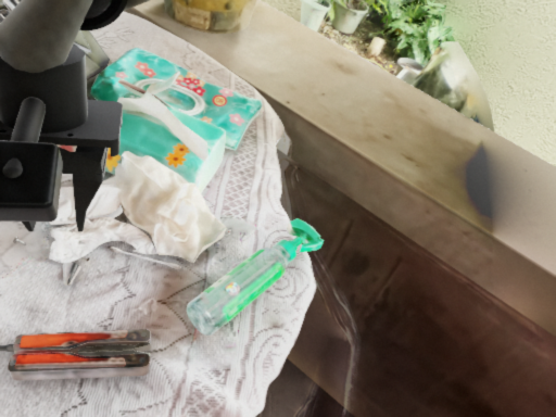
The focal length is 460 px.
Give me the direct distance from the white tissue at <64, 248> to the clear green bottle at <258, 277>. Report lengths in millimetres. 190
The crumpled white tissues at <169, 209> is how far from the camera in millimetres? 452
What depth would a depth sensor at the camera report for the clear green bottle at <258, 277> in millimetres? 435
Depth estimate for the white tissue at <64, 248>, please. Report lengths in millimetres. 442
